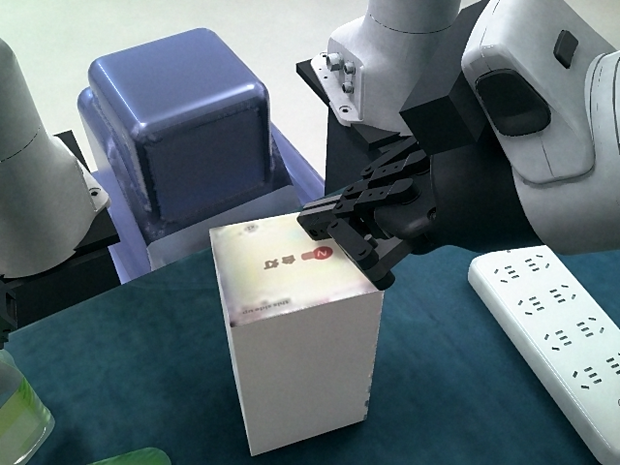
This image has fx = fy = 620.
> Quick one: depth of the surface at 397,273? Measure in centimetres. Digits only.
67.3
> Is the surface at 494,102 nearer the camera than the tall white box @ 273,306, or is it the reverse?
surface at 494,102
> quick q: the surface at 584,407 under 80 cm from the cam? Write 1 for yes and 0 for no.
1
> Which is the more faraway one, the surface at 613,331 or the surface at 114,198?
surface at 114,198
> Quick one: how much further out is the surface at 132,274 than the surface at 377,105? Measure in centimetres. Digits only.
30.2
